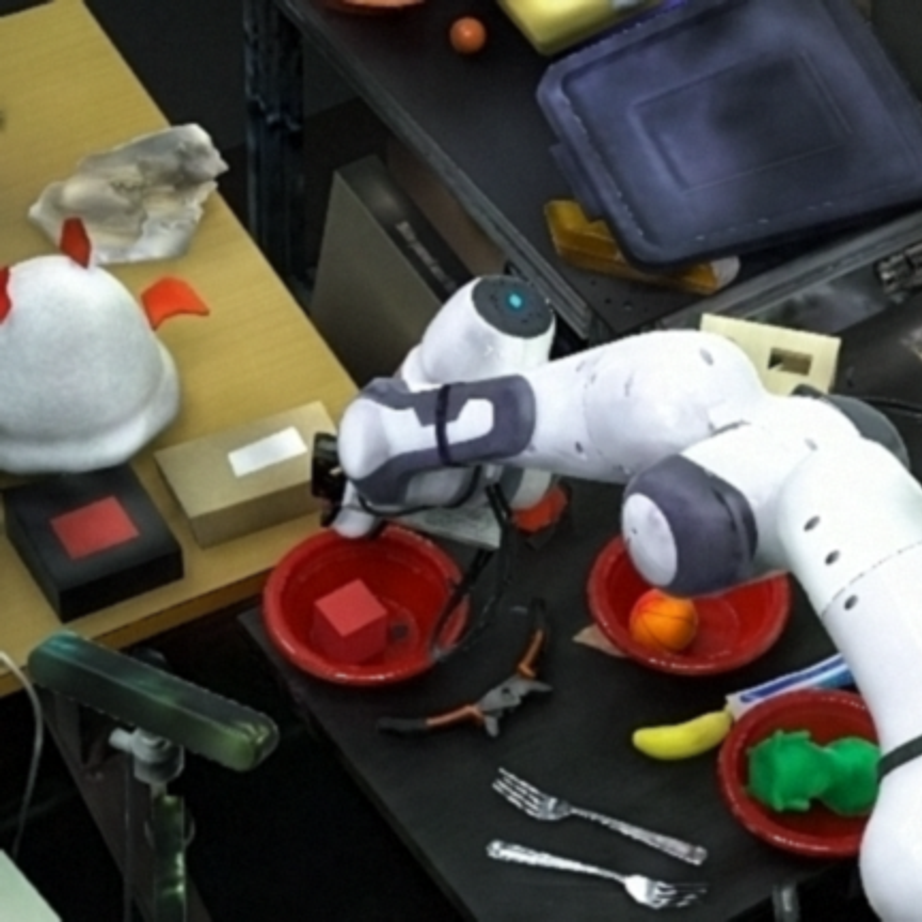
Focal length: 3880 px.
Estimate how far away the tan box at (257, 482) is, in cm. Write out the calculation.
Physical span ~ 9.7 cm
Endpoints: (239, 427), (272, 527)
Span in the image = sqrt((272 - 239)**2 + (527 - 427)**2) = 105 px
Depth = focal length * physical span / span in the image = 3880 * 9.7 / 105 = 358.4 cm
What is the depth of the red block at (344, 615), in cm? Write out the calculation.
Physical span ~ 6.7 cm
Endpoints: (333, 591), (366, 659)
Span in the image = sqrt((366 - 333)**2 + (659 - 591)**2) = 76 px
Depth = focal length * physical span / span in the image = 3880 * 6.7 / 76 = 342.1 cm
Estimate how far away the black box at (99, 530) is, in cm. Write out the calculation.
Physical span ~ 12.5 cm
Endpoints: (21, 561), (157, 509)
Span in the image = sqrt((157 - 21)**2 + (561 - 509)**2) = 146 px
Depth = focal length * physical span / span in the image = 3880 * 12.5 / 146 = 332.2 cm
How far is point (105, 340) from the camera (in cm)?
333.9
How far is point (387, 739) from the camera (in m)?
3.325
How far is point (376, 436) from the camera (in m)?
3.004
